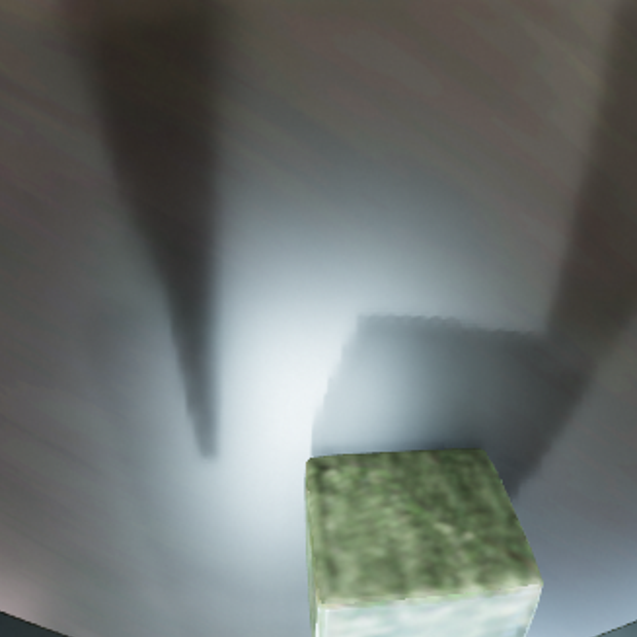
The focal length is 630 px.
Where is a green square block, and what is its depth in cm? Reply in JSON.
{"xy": [410, 540], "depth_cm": 8.0}
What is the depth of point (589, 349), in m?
0.09
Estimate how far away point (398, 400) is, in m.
0.10
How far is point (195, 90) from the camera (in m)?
0.07
